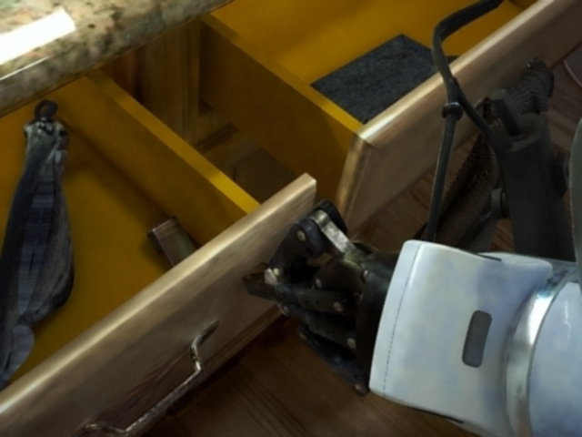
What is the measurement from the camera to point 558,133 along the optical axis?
1830 millimetres

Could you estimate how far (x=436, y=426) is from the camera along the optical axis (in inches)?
50.62

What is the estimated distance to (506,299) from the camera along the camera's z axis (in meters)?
0.28

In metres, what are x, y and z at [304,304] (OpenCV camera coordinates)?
(0.008, 0.050, 0.404)

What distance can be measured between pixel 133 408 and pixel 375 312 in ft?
0.69

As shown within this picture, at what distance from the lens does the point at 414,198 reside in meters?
1.62

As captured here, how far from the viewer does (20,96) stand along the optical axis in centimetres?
43.6

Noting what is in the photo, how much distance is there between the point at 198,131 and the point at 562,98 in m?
1.51

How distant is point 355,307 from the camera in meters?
0.38

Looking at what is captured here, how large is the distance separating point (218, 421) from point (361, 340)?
3.142 feet

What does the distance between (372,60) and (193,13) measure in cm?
26.9

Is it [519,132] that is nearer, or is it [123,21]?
[519,132]

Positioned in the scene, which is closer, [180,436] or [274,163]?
[274,163]

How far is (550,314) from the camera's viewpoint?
0.889ft

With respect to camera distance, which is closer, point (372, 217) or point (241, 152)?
point (372, 217)

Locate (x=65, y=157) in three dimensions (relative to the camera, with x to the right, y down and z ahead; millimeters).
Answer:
(-174, -47, 532)

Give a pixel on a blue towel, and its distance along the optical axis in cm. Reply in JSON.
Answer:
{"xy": [31, 265], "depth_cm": 47.3}

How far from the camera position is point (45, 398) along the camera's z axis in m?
0.37
